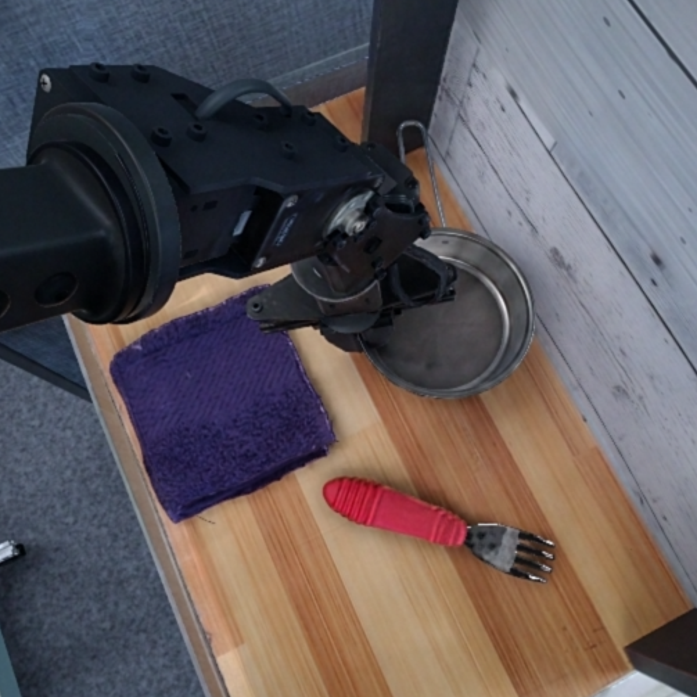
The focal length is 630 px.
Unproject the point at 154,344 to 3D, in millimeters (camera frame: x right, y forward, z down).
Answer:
(-117, 382, -3)

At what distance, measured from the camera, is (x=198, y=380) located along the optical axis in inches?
14.94

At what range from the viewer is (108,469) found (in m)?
0.959

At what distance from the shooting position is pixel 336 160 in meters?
0.177

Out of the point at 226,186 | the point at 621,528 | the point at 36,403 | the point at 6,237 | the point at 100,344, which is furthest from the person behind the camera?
the point at 36,403

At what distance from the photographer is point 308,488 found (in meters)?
0.369

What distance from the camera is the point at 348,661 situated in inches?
13.57

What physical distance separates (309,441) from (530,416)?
13.4cm

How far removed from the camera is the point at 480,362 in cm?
36.7

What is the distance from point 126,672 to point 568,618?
2.459 ft

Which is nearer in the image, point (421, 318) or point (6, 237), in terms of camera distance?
point (6, 237)

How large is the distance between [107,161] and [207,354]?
0.264 m

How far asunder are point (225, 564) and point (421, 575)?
0.365ft

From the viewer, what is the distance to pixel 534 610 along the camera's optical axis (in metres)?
0.353

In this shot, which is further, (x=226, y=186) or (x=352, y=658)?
(x=352, y=658)

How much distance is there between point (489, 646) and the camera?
1.140 ft

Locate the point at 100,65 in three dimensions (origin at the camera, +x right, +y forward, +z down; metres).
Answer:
(-0.058, 0.148, -0.066)
